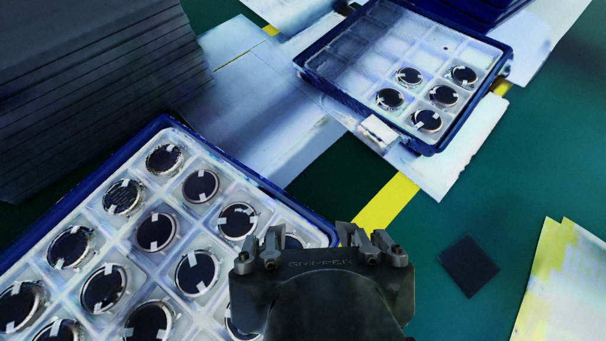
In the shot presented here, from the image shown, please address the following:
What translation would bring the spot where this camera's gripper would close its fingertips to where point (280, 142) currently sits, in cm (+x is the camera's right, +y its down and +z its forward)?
(-4.3, -9.9, 12.4)

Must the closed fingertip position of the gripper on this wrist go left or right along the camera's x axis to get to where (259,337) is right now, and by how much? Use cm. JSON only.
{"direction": "left", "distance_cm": 4.7}

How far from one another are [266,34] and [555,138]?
0.547m

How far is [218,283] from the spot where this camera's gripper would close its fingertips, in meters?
0.115

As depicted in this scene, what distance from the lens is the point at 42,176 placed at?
1.010 ft

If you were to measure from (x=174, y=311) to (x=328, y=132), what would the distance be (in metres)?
0.296

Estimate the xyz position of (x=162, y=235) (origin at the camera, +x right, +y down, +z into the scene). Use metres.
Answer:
(-0.151, 0.070, 0.239)

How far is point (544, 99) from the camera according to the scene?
1.289ft

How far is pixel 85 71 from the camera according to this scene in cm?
26.4

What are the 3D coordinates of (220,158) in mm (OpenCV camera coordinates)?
(-112, -16, 301)

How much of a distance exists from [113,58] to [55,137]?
0.130 metres

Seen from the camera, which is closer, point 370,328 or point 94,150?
point 370,328

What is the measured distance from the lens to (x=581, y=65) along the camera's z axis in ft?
1.405

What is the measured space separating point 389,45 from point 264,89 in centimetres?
25.5

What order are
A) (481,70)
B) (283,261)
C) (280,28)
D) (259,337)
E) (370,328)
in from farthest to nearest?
(280,28) > (481,70) > (259,337) > (283,261) > (370,328)

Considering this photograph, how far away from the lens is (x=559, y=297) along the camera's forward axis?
26.2cm

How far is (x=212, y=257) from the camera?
23.0cm

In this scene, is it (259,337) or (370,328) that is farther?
(259,337)

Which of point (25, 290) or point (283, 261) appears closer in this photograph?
point (283, 261)

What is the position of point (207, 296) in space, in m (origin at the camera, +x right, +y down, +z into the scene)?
(-0.097, 0.129, 0.226)

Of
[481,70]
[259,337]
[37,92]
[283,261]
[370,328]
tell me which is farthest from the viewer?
[481,70]

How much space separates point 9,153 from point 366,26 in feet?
1.913

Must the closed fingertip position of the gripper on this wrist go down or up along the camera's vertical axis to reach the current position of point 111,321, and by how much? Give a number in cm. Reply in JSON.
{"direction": "down", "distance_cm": 8.8}

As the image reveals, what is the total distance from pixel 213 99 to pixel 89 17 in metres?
0.169

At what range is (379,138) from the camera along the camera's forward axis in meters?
0.328

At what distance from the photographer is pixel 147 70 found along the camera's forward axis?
30.9 centimetres

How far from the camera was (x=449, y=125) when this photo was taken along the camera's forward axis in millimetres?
337
